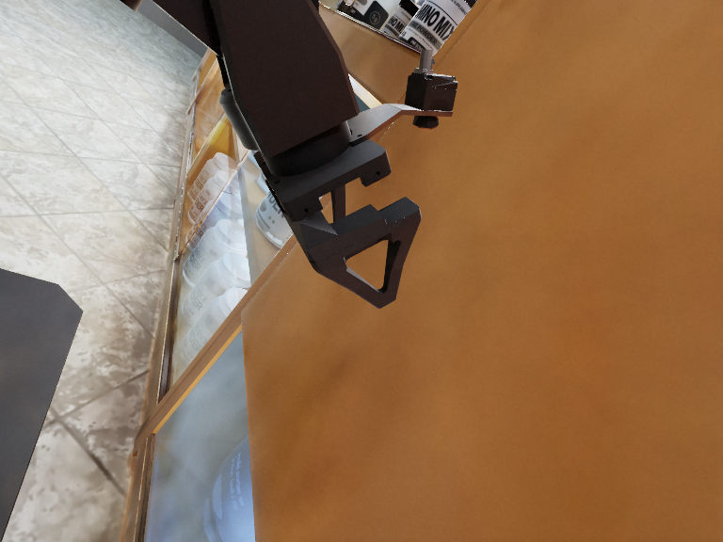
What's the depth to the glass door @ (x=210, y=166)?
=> 145 centimeters
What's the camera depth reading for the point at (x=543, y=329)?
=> 27 centimeters
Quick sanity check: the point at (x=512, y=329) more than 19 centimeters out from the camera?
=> yes
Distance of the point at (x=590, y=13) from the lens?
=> 34 centimeters
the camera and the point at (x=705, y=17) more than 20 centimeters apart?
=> yes
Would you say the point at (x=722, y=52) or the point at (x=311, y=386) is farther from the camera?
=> the point at (x=311, y=386)
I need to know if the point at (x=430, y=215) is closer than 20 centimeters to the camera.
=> no
